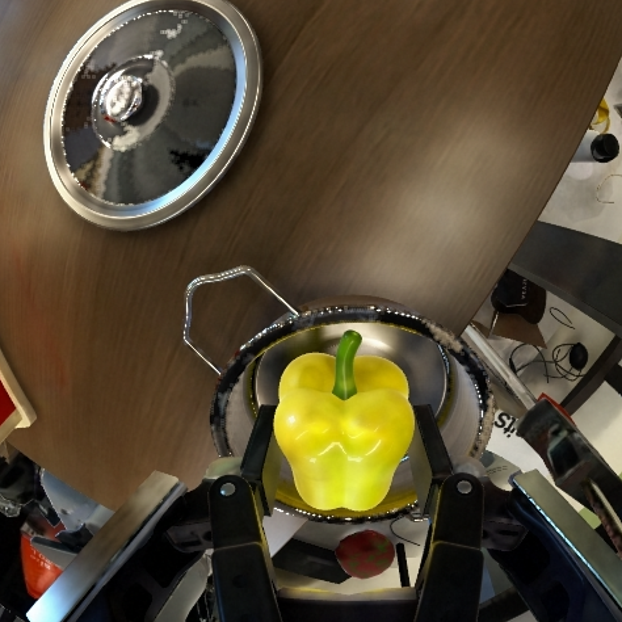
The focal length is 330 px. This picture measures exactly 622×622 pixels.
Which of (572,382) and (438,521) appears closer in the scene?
(438,521)

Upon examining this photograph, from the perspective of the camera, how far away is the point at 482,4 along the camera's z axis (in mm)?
74

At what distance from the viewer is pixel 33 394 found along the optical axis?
15.3 cm

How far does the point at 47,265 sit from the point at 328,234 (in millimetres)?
130

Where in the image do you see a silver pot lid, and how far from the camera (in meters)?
[126, 88], 0.084 meters

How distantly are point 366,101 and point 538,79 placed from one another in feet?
0.222

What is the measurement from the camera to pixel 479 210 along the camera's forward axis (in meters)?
0.104

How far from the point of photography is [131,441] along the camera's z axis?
0.156 m

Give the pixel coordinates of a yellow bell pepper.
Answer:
[357, 440]

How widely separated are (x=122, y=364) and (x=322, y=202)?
113 millimetres

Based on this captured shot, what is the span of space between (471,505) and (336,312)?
0.204ft

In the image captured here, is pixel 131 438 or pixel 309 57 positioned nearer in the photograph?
pixel 309 57

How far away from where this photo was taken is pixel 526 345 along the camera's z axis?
2.799ft

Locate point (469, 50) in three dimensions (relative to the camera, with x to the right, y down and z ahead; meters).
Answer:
(0.052, -0.093, 0.083)

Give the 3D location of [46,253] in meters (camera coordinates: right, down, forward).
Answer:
(-0.123, -0.029, 0.121)

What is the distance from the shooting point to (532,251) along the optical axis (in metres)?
0.357

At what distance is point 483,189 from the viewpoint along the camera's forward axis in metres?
0.101

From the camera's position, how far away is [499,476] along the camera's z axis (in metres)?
1.050

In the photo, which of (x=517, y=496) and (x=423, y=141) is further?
(x=423, y=141)
